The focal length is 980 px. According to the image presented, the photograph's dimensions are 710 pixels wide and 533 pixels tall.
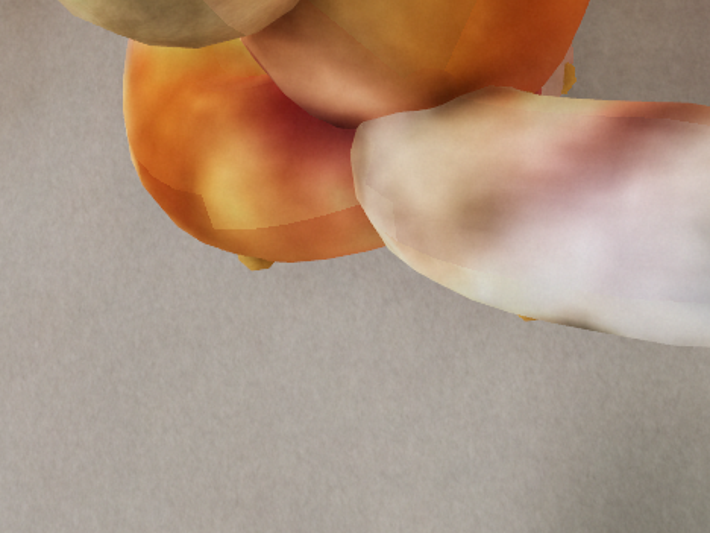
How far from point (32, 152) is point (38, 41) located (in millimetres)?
40

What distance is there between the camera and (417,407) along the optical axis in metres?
0.29

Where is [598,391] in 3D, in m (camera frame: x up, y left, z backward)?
(-0.036, -0.070, -0.279)

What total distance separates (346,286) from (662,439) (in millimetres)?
104

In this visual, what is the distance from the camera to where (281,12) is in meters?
0.17

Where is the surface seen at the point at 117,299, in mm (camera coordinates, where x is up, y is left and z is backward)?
(-10, 76, -331)

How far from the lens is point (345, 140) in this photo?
0.655 ft

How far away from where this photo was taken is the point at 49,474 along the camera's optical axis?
0.33m

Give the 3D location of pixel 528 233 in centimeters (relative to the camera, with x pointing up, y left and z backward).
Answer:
(0.5, -2.8, -15.5)

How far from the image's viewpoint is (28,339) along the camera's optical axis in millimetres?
339

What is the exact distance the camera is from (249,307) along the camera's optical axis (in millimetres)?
317

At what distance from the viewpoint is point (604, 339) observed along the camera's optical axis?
11.01 inches

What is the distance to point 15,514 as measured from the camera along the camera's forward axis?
13.08 inches

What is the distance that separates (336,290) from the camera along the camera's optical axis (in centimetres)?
30.7

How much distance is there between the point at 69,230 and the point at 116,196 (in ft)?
0.06
